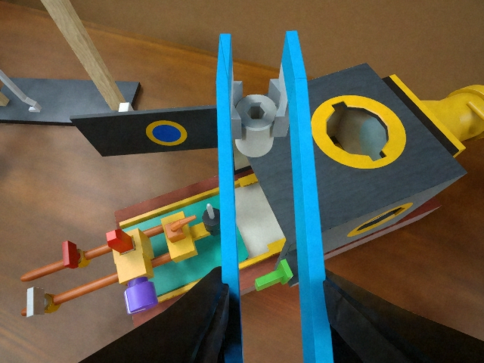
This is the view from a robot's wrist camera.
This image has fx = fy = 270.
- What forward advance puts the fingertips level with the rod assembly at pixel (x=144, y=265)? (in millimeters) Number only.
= 141
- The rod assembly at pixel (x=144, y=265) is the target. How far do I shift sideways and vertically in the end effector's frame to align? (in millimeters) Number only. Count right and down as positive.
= (-95, 86)
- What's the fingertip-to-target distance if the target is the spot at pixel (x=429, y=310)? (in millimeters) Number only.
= 335
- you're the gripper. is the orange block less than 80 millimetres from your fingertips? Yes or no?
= No
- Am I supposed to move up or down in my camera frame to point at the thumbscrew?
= down
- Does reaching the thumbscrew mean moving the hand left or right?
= left
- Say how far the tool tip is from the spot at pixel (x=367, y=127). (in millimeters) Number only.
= 261
